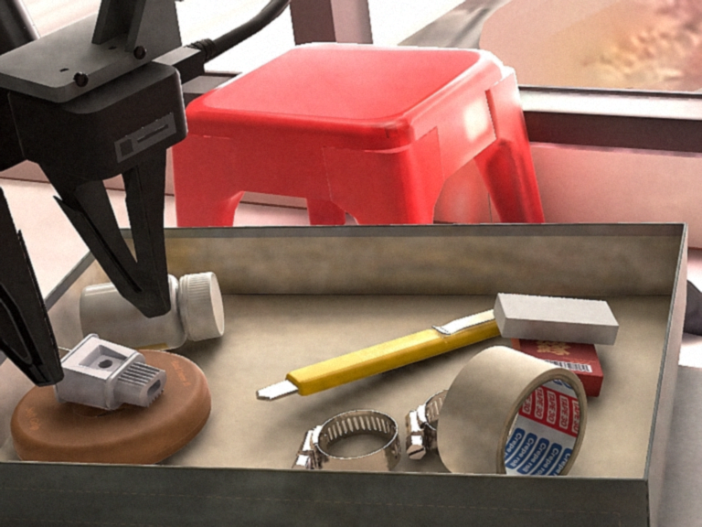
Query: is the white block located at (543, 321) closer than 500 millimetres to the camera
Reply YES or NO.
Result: NO
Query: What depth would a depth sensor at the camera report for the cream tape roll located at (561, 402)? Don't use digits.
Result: five hundred sixty-three millimetres
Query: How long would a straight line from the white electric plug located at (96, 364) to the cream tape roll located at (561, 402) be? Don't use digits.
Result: two hundred five millimetres
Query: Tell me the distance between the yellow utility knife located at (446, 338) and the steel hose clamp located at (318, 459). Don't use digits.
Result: one hundred millimetres
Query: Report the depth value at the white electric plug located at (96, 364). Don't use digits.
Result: six hundred thirty-four millimetres
